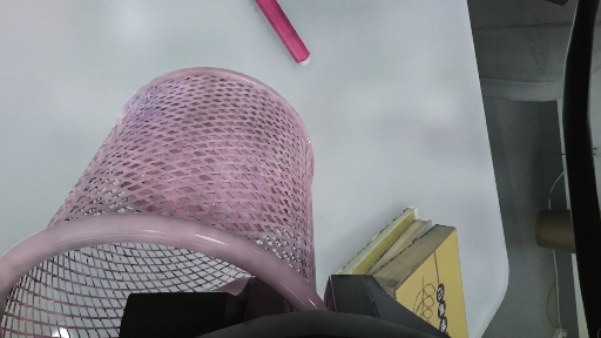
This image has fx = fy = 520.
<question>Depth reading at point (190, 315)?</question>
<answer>8.4 centimetres</answer>
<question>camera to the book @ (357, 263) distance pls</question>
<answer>51.3 centimetres</answer>
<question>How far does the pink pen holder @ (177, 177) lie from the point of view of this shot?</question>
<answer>12.5 centimetres</answer>
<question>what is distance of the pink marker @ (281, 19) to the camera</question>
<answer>41.7 centimetres</answer>
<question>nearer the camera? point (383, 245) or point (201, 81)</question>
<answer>point (201, 81)</answer>
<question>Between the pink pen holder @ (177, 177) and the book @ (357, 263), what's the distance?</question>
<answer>40.7 centimetres</answer>
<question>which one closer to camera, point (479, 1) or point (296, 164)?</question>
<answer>point (296, 164)</answer>
